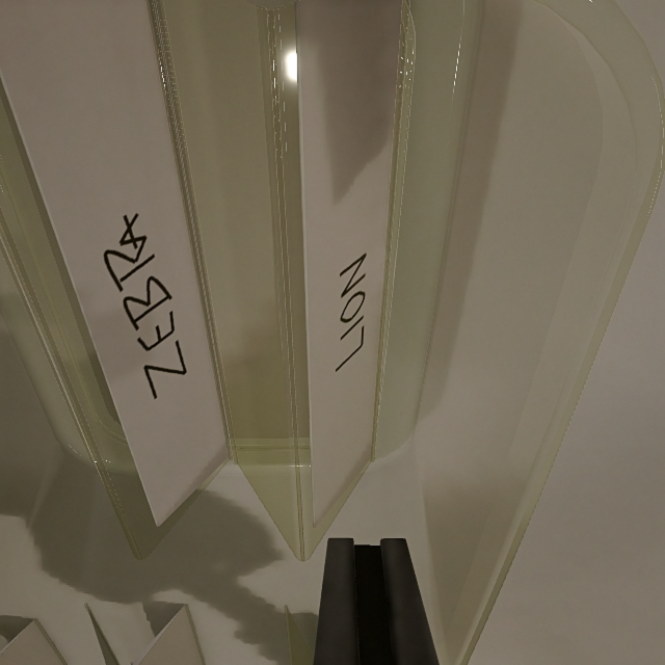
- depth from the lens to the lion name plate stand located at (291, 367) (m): 0.174
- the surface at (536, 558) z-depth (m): 0.350
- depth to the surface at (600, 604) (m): 0.388
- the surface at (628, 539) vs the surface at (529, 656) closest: surface at (628, 539)
